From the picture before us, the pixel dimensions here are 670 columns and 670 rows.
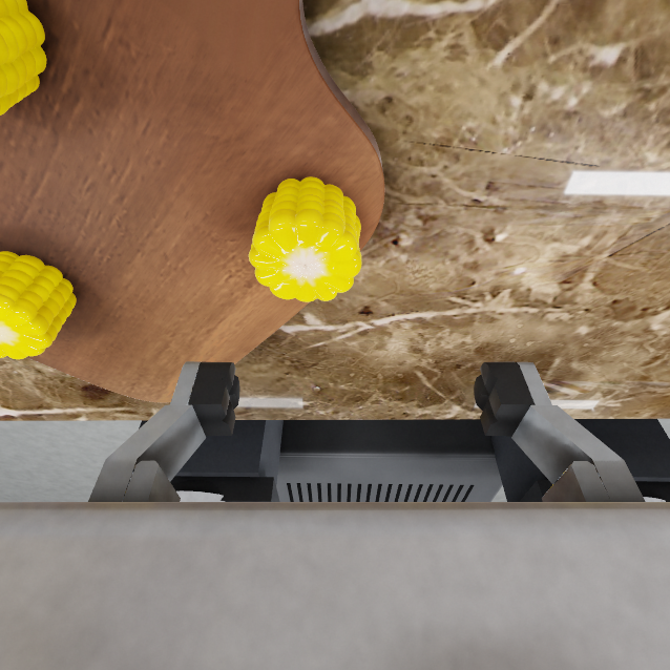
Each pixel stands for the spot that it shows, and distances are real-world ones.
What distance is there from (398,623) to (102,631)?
0.052m

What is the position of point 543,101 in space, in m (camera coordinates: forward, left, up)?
(0.164, -0.085, 0.096)

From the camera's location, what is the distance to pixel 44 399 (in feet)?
1.089

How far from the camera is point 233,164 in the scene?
0.550 ft

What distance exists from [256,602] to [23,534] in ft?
0.164

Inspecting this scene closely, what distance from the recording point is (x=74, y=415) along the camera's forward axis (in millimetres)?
349

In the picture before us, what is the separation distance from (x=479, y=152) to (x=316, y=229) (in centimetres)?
8.7

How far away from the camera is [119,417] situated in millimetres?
351

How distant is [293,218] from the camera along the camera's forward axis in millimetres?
151

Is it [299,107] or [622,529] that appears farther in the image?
[299,107]

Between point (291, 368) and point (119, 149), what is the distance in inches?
6.91

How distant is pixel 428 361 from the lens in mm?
291

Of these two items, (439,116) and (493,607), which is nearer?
(493,607)

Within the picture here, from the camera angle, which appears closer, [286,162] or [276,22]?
[276,22]

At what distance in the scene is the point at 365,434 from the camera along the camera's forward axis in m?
0.613

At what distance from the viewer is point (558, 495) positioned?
11.0cm

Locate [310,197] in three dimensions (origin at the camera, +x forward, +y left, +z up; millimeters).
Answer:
(157, 10, 53)

